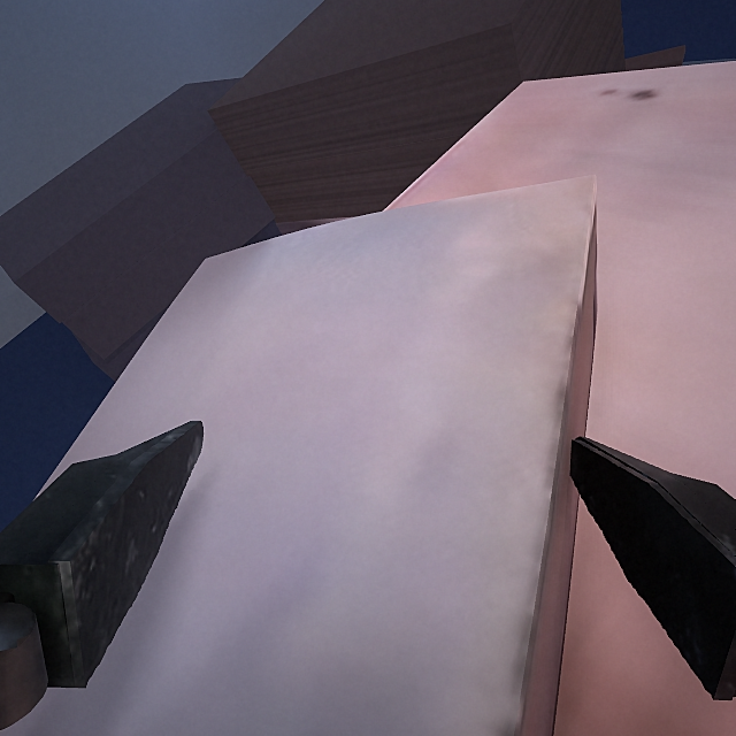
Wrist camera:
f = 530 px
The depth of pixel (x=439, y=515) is 10.7cm.
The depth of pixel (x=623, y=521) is 10.2cm.
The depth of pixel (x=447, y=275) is 15.8cm.
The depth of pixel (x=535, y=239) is 15.2cm.
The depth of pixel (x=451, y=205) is 18.3cm.
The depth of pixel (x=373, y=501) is 11.7cm.
